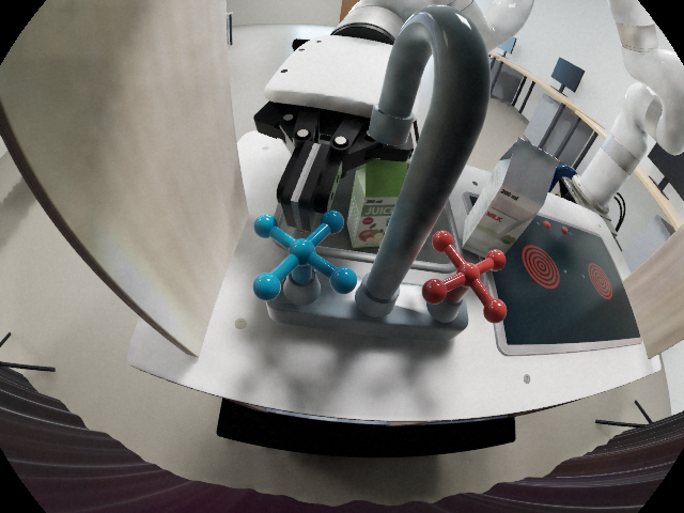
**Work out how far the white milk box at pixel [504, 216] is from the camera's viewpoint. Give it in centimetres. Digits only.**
17.5

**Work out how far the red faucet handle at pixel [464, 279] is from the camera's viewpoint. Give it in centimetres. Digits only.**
12.7

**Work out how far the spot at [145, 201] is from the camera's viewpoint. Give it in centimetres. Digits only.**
8.1

